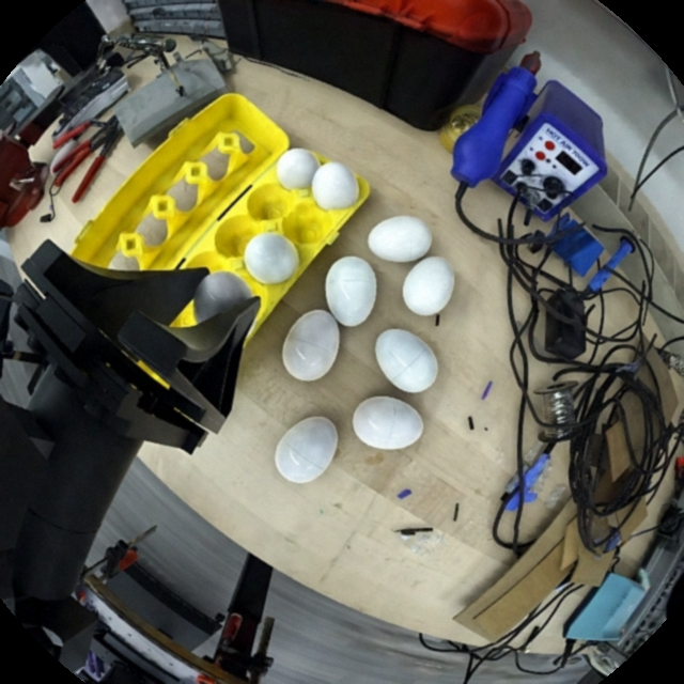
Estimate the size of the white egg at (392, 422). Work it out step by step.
True size ≈ 5.9 cm
Endpoints: (352, 422), (422, 422)
Size in the image = 422 - 352 = 70 px
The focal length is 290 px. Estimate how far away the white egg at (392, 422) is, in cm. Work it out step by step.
Distance = focal length × true size / size in the image = 290 × 5.9 / 70 = 24.4 cm
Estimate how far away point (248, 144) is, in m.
0.30
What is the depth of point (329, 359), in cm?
23.6
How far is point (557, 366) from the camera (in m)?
0.29
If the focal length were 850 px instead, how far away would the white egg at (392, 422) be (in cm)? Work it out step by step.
Distance = focal length × true size / size in the image = 850 × 5.9 / 70 = 71.6 cm
